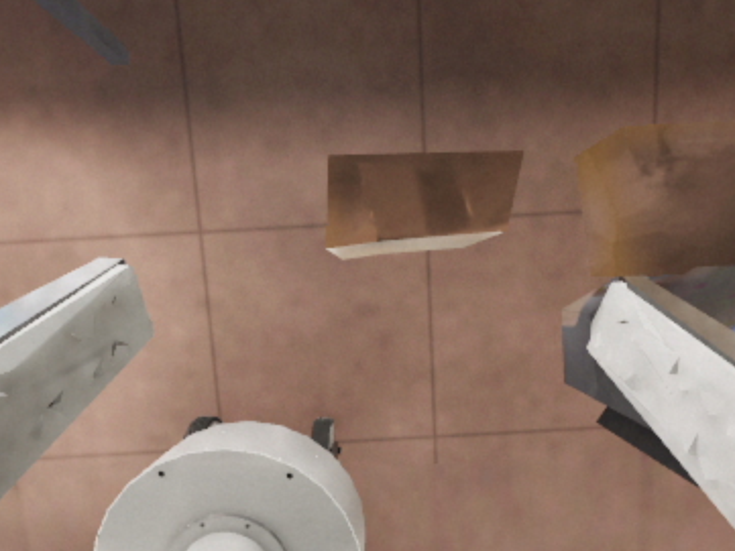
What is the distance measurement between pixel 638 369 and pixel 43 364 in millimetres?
86

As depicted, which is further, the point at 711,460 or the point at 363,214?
the point at 363,214

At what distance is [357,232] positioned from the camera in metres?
0.690

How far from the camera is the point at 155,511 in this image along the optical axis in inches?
27.55

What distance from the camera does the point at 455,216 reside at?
69.3 centimetres

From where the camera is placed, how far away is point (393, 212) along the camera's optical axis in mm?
689

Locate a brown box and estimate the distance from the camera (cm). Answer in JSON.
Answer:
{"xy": [457, 200], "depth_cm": 69.2}

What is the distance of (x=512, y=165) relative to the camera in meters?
0.684

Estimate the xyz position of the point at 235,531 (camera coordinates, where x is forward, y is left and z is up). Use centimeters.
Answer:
(68.5, 25.6, -49.9)

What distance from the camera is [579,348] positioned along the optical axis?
36.51 inches

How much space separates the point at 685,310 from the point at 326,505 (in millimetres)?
786

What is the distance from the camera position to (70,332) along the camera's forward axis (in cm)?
5.5

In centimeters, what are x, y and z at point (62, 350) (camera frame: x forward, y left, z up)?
(5.3, 4.2, -1.1)

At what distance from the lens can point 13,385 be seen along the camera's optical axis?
45 mm

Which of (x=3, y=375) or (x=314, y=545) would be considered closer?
(x=3, y=375)

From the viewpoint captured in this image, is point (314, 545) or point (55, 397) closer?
point (55, 397)

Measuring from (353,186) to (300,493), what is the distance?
0.586 m

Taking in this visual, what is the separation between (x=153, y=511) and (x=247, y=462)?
211 mm
